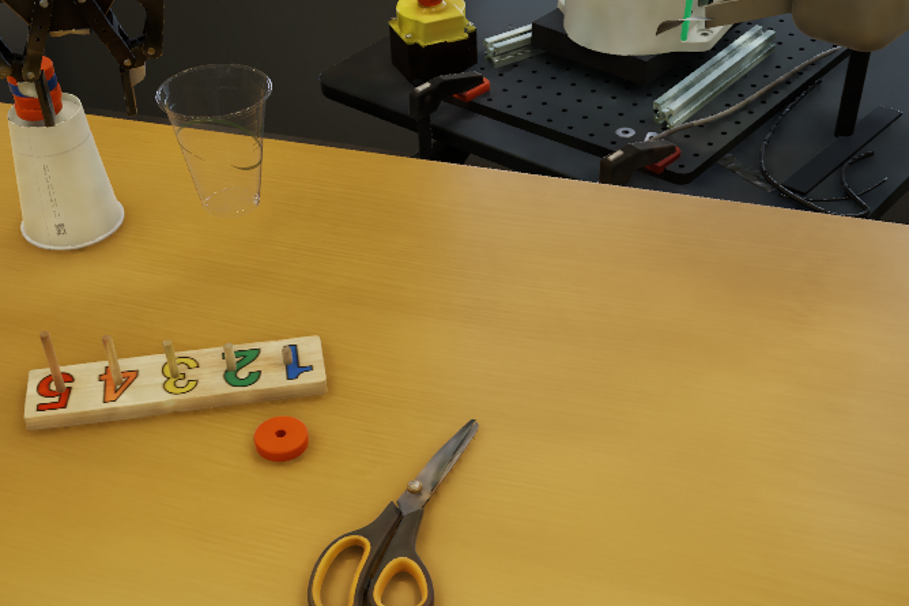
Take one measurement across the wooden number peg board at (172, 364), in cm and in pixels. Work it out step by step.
Real size: about 21.4 cm
Opposite edges: (28, 382), (320, 347)
Size in pixels = sqrt((320 - 28)^2 + (382 - 347)^2) = 294 px
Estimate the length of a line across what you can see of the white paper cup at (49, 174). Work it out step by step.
Real size: about 7.1 cm
Opposite edges: (17, 183), (101, 162)
Size in pixels = sqrt((101 - 17)^2 + (183 - 162)^2) = 87 px
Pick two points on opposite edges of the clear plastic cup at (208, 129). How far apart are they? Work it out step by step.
Real size: about 11.9 cm
Opposite edges: (201, 204), (216, 64)
Size in pixels = sqrt((216 - 201)^2 + (204 - 64)^2) = 141 px
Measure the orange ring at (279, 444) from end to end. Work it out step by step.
Real size: about 3.8 cm
Opposite edges: (253, 438), (308, 438)
Size in pixels = 308 - 253 = 55 px
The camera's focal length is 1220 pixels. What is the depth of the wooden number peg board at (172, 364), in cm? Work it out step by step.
Depth = focal length * real size / size in pixels = 1220 * 21.4 / 294 = 88.8 cm
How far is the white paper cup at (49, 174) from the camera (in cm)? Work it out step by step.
Depth = focal length * real size / size in pixels = 1220 * 7.1 / 87 = 99.6 cm
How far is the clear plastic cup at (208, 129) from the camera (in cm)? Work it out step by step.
Depth = focal length * real size / size in pixels = 1220 * 11.9 / 141 = 103.0 cm
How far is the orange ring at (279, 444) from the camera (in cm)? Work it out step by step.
Depth = focal length * real size / size in pixels = 1220 * 3.8 / 55 = 84.3 cm
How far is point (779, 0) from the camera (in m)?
1.090
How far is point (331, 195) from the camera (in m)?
1.079
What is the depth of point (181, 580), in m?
0.754
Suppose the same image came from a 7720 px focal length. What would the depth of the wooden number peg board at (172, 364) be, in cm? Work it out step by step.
Depth = focal length * real size / size in pixels = 7720 * 21.4 / 294 = 561.9 cm
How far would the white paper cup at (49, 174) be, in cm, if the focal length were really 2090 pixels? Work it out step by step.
Depth = focal length * real size / size in pixels = 2090 * 7.1 / 87 = 170.6 cm
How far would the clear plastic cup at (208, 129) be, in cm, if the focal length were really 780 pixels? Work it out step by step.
Depth = focal length * real size / size in pixels = 780 * 11.9 / 141 = 65.8 cm
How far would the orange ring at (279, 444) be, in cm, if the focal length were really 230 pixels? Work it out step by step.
Depth = focal length * real size / size in pixels = 230 * 3.8 / 55 = 15.9 cm
